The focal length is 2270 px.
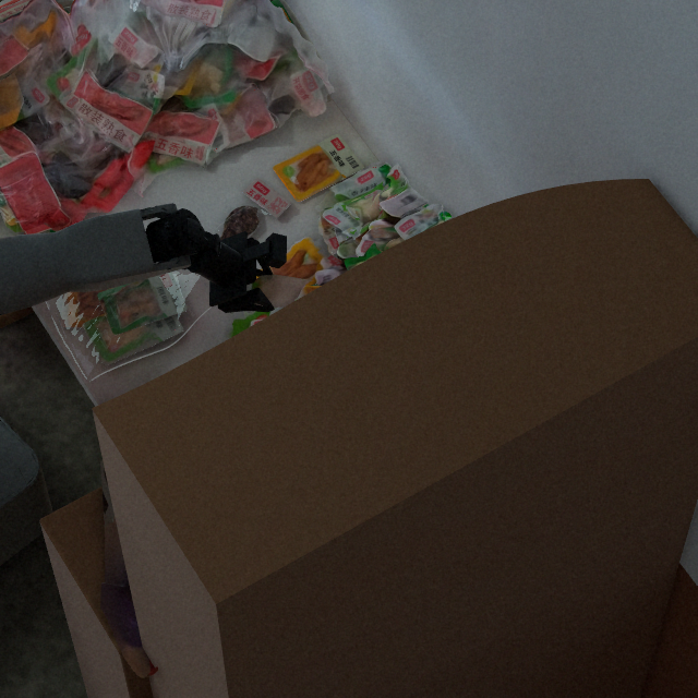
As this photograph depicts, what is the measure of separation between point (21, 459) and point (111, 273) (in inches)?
36.14

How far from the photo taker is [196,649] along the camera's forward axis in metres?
2.791

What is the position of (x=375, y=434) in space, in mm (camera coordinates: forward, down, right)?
(2612, 99, 31)

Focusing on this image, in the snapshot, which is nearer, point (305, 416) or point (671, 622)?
point (305, 416)

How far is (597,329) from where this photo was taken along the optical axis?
8.797ft

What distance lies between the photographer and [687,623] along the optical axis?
11.236 feet

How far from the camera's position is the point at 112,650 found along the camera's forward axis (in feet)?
10.853

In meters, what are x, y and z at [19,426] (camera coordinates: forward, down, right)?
(4.287, 0.147, -0.624)

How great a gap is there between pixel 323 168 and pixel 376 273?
0.962 metres

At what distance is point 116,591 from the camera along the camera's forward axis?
128.32 inches

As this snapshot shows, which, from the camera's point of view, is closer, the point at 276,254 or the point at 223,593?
the point at 223,593

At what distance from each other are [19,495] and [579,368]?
156.1 cm

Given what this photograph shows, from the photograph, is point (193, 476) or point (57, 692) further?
point (57, 692)

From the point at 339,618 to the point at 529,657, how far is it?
0.609 m

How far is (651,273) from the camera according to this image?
2721 millimetres

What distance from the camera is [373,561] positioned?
8.735ft

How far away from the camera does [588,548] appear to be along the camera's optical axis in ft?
10.002
